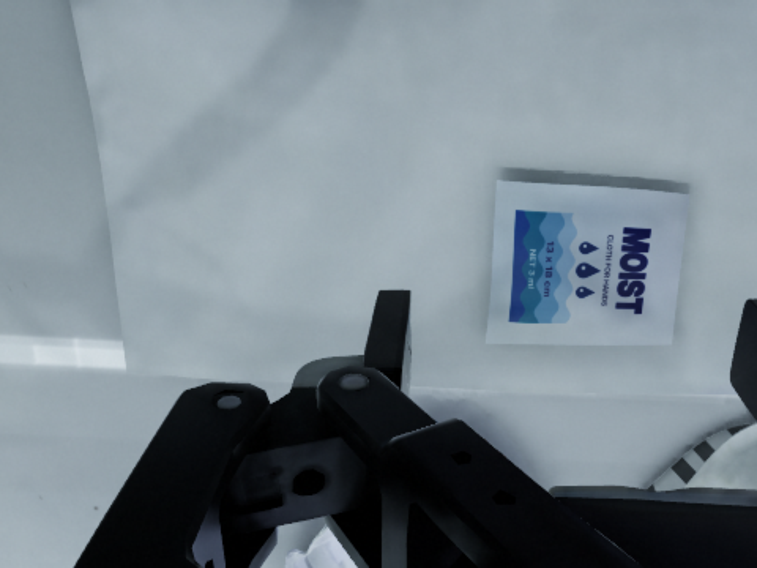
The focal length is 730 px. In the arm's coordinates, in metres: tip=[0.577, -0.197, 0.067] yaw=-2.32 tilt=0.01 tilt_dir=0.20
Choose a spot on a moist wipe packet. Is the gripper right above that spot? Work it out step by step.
Moist wipe packet: pixel (540, 281)
Going straight down, the gripper lands at: (540, 245)
Offset right in the image ≈ 0.001 m
Offset up in the image ≈ -0.013 m
Image right, in the arm's axes = (cos(yaw), sin(yaw)) = (cos(-2.32), sin(-2.32)) = (-0.681, -0.732)
Image up, in the arm's axes = (-sin(yaw), cos(yaw)) = (0.732, -0.681)
Move = offset right × image right + offset up × image up = 0.001 × (-0.681, -0.732) + (-0.013) × (0.732, -0.681) = (-0.010, 0.008) m
Target = tip + move = (0.577, -0.197) + (-0.010, 0.008) = (0.567, -0.189) m
Length of the move = √((-0.010)² + 0.008²) = 0.013 m
Lined up (within 0.02 m)? 0.013 < 0.02, so yes
